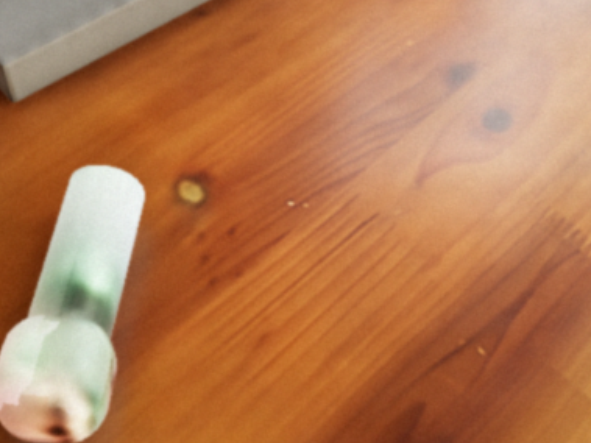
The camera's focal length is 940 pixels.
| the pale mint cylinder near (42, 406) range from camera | 304 mm |
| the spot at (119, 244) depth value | 347 mm |
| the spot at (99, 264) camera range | 337 mm |
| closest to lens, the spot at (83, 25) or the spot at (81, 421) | the spot at (81, 421) |
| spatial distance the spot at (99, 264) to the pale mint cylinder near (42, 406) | 55 mm |
